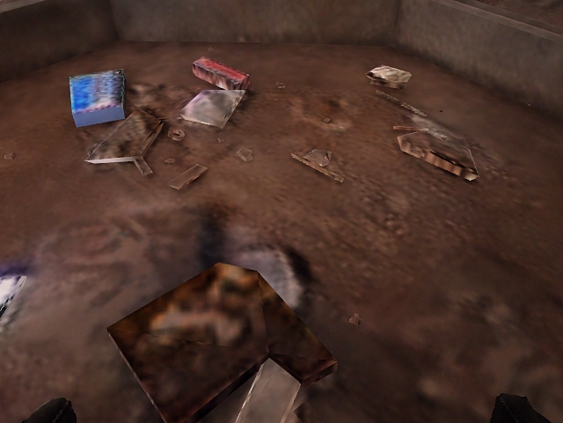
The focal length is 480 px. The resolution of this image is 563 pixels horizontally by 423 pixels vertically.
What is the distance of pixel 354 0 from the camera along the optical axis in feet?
0.871

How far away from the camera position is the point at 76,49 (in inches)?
10.44

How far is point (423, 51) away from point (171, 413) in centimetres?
23.4

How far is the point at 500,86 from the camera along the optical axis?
0.250 meters

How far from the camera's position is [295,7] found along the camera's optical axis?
0.268 m

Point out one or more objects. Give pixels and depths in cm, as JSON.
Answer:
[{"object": "red block", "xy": [237, 77], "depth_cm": 23.6}, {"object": "blue block", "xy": [91, 105], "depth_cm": 21.6}]

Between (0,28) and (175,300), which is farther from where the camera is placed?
(0,28)

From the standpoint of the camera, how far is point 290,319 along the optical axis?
14.0cm

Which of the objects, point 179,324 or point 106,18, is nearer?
point 179,324

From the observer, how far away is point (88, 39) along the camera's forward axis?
0.267 metres

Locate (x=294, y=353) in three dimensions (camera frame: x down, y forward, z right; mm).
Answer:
(39, 132, 4)

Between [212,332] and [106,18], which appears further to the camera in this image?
[106,18]

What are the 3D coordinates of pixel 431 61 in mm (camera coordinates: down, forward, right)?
(-85, 271, 85)

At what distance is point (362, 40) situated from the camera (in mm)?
282

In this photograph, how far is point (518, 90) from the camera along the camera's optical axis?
9.62 inches

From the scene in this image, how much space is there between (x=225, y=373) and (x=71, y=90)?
0.163 meters

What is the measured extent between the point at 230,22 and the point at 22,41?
109mm
